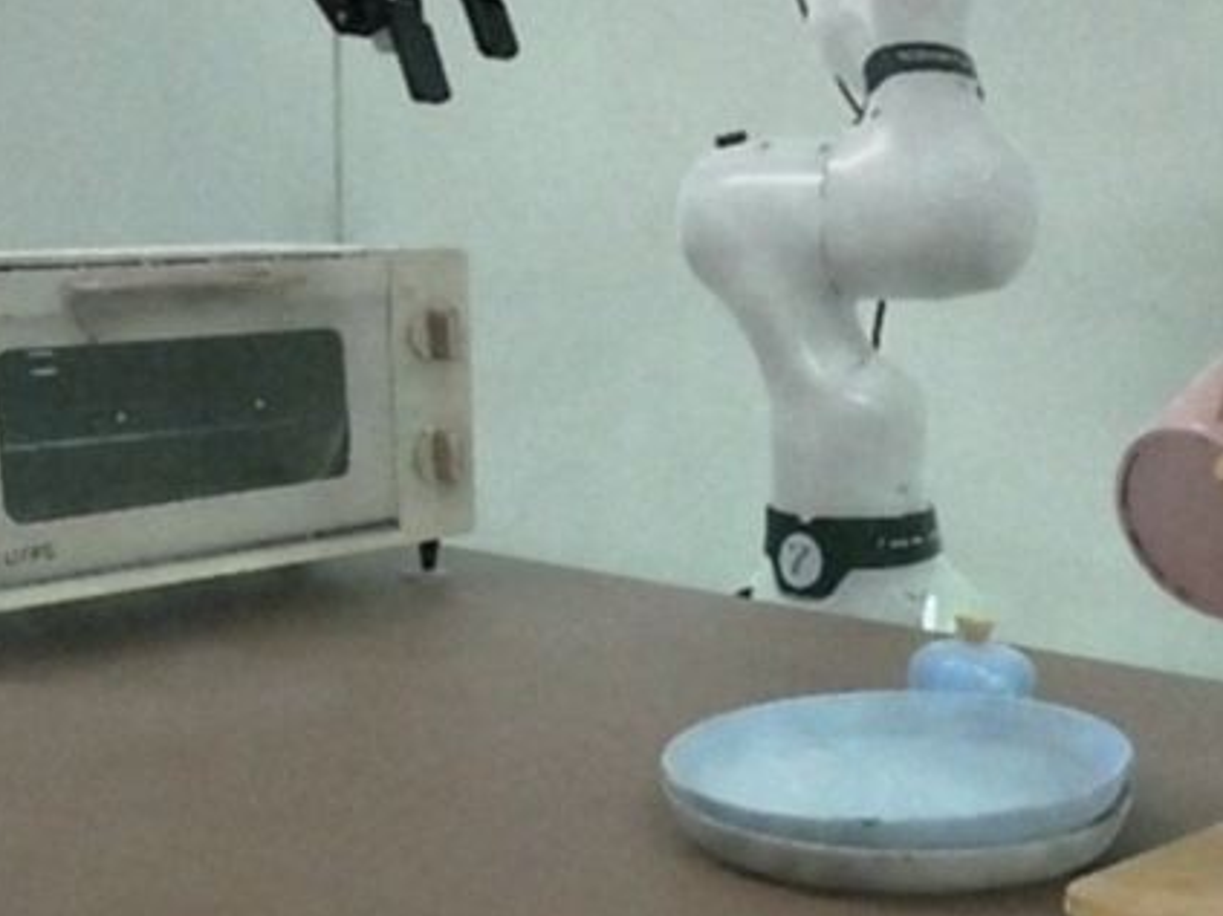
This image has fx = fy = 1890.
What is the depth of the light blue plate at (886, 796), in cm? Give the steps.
Actual span ≈ 18.3 cm
Edges: (664, 770), (1130, 770)
Apparent span = 1130 - 664 = 466 px
Distance from the camera = focal length · actual span / apparent span = 1890 · 18.3 / 466 = 74.2 cm
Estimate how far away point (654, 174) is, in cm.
183.8
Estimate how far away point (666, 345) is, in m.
1.87
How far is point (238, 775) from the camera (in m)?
0.80
